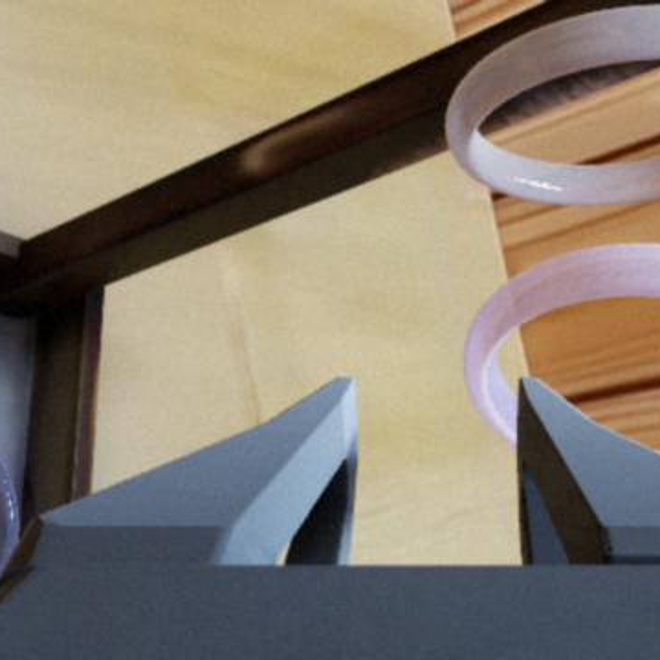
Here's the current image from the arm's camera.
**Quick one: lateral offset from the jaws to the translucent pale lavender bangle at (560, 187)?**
0.025 m to the right.

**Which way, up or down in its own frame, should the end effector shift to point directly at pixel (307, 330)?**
Down.

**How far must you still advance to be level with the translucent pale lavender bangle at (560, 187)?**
0.075 m.

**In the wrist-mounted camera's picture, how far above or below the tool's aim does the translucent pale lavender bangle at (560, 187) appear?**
0.009 m up.

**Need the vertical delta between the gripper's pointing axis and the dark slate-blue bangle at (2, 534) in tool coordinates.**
0.107 m down.

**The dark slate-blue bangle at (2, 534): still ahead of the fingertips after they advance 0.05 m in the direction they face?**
Yes.

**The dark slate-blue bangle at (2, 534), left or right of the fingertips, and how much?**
0.130 m to the left.

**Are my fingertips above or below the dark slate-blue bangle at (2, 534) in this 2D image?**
Above.

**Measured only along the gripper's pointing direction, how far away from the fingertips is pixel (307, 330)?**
0.261 m.

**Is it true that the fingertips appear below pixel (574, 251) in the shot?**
Yes.

